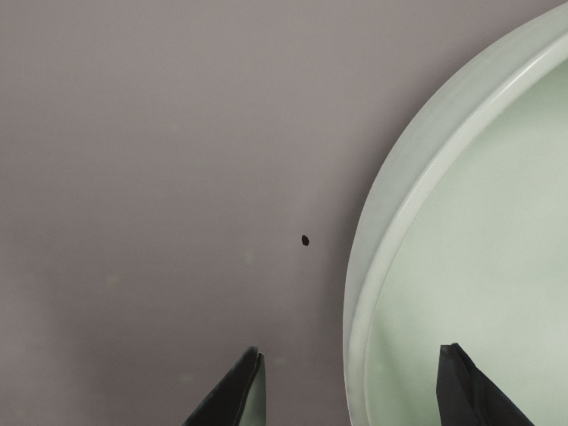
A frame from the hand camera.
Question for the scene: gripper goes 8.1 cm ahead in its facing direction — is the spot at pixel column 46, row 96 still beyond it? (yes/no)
no

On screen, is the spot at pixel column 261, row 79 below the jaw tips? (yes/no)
no

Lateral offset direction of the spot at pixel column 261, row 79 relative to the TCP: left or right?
left

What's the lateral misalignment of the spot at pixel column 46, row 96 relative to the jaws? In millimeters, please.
68 mm left

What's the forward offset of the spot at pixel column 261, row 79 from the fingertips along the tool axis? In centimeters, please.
5.9 cm

